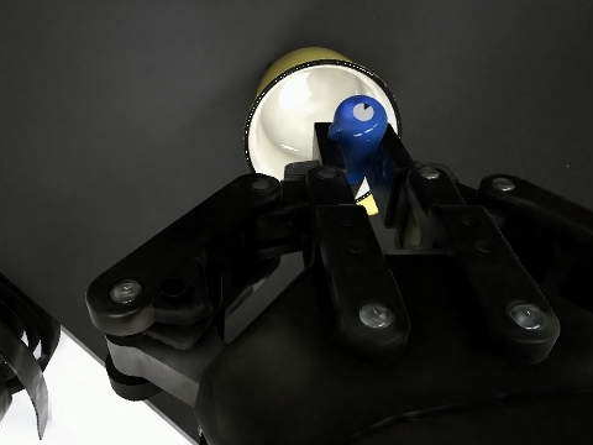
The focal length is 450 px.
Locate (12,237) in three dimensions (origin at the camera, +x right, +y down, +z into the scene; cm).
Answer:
(-25.3, 1.4, 39.4)

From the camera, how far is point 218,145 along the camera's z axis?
36.3 cm

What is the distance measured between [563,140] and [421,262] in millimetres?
347

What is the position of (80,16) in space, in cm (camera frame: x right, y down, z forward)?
(-15.1, -14.4, 31.0)

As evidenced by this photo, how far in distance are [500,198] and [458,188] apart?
15 mm

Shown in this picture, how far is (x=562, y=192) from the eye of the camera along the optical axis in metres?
0.40

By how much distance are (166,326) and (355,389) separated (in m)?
0.04

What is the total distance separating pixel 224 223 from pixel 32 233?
0.36 meters

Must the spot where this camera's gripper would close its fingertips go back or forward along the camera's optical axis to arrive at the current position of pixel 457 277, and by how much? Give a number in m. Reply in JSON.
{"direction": "back", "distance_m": 0.078}

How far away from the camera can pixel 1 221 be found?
38.6 cm

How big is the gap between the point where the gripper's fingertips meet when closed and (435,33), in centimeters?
21.0

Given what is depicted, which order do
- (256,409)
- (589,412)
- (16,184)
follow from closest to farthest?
(589,412) < (256,409) < (16,184)

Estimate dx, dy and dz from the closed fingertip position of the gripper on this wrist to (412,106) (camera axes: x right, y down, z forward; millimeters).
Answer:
(70, -62, 188)

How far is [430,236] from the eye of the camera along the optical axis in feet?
0.36

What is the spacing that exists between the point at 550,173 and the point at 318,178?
0.34 m

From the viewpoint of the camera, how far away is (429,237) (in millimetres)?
109

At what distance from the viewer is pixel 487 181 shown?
4.96 inches

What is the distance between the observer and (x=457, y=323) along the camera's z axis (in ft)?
0.28

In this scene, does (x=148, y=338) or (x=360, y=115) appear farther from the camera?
(x=360, y=115)

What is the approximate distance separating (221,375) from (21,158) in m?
0.36

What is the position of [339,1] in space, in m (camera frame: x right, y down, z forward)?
(0.029, -0.153, 0.317)

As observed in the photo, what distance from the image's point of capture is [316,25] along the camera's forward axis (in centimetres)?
32.4

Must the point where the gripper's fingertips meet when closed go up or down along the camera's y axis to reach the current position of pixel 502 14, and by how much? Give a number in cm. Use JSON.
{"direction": "up", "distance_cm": 11.9}

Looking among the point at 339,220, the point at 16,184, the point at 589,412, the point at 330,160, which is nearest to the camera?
the point at 589,412

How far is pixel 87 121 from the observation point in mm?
347

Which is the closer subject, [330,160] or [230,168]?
[330,160]
